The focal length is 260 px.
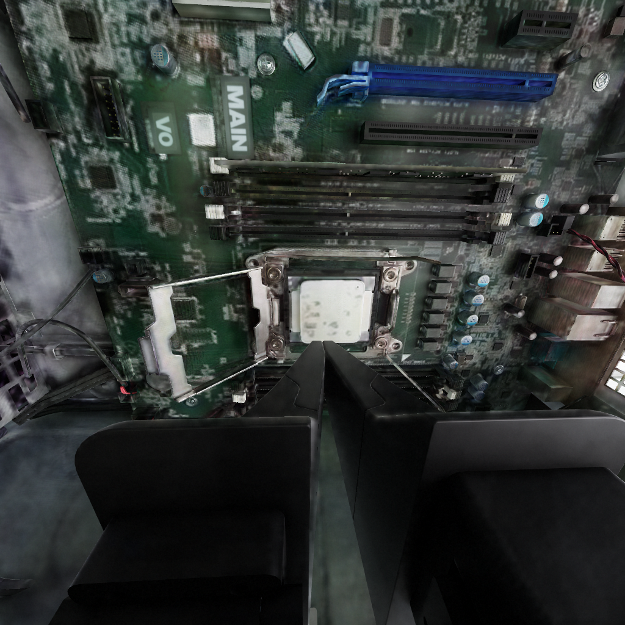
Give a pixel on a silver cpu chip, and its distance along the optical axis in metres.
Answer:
(332,308), 0.159 metres

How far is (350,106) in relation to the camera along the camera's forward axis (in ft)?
0.418

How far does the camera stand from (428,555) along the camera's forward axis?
41 millimetres

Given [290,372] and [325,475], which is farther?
[325,475]

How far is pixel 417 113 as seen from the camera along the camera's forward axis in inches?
5.12

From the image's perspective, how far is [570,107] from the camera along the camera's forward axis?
0.434 feet

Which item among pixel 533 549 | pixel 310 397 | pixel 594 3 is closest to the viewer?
pixel 533 549

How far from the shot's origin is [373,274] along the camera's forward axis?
0.159m

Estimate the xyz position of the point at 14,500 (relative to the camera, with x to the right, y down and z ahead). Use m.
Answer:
(-0.164, 0.103, 0.142)

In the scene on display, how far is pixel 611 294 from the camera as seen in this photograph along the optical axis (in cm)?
14.3

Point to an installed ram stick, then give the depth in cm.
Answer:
[317, 167], 10.9 cm

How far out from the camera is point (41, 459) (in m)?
0.165

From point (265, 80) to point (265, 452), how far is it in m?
0.156

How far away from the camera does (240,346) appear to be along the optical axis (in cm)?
17.6

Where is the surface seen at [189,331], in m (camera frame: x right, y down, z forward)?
(-0.080, 0.013, 0.170)

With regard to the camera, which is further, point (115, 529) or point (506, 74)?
point (506, 74)

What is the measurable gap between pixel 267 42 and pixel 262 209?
0.231ft

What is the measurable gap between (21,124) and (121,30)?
0.237 ft

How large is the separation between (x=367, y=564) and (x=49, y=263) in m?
0.217
